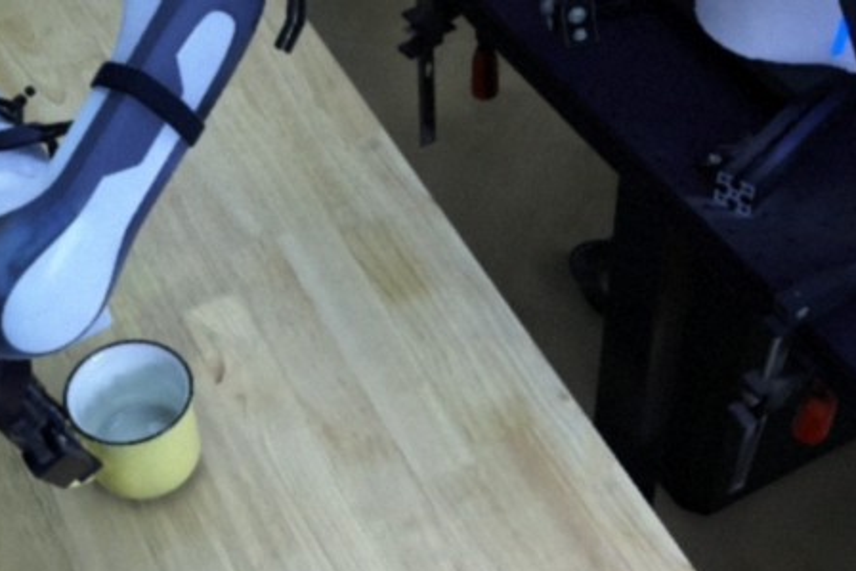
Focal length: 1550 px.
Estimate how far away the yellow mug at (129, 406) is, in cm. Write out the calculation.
Real size: about 11.9 cm
Endpoints: (122, 339), (139, 498)
Size in pixels = sqrt((139 - 122)^2 + (498 - 339)^2) = 160 px
Distance = focal length * real size / size in pixels = 1550 * 11.9 / 160 = 115.3 cm
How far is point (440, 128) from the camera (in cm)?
232.0
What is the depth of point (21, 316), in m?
0.82
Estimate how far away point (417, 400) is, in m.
1.20
